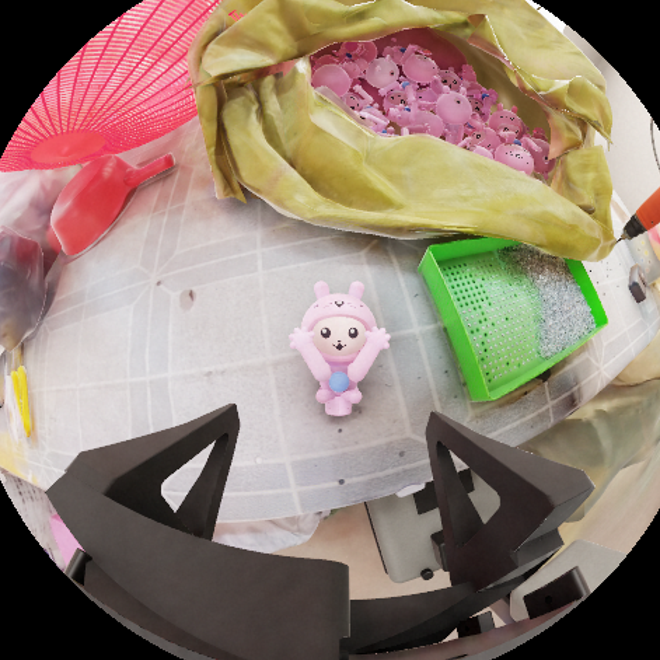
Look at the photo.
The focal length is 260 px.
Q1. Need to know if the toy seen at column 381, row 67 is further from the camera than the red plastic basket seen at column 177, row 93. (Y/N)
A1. Y.

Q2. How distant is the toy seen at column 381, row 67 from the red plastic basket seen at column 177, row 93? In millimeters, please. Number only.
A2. 303

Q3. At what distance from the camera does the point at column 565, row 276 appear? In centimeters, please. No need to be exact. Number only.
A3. 23

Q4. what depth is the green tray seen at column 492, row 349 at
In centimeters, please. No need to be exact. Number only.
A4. 21

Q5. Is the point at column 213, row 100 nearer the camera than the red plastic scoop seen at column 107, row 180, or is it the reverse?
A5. point at column 213, row 100

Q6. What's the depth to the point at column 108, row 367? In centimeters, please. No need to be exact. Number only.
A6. 22

